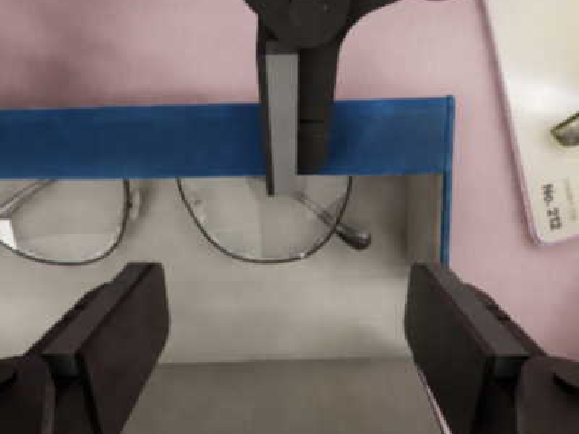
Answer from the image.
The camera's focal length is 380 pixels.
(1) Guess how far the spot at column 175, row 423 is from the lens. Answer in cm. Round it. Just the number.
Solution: 11
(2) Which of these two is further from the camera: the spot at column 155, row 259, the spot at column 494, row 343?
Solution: spot at column 155, row 259
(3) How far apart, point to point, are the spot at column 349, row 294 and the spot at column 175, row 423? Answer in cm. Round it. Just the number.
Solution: 7
